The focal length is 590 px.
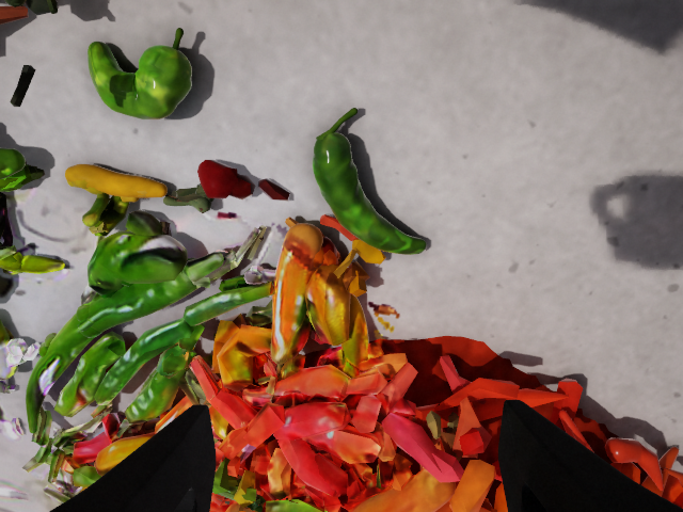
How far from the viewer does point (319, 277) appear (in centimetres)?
41.2

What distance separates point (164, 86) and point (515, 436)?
0.312m

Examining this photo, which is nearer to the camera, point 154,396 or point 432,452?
point 432,452

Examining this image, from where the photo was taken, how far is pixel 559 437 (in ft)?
0.291

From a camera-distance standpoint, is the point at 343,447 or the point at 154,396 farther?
the point at 154,396

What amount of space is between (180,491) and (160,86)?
303mm

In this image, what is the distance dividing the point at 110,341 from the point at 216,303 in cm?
9.3

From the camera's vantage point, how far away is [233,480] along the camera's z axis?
434mm

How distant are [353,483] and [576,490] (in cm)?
37.2

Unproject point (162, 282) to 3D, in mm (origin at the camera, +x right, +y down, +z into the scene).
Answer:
(-125, 18, 415)

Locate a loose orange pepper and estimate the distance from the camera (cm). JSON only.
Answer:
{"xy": [288, 312], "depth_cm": 42.2}

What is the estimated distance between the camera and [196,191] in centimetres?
40.2

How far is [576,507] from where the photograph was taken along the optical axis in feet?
0.248

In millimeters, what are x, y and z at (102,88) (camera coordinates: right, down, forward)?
(-143, -101, 357)

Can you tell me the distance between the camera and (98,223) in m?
0.402

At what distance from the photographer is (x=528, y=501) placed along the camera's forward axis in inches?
3.85

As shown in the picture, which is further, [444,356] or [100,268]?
[444,356]

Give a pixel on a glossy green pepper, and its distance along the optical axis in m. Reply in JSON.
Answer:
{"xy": [172, 72], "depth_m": 0.349}

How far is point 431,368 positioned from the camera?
0.465 metres
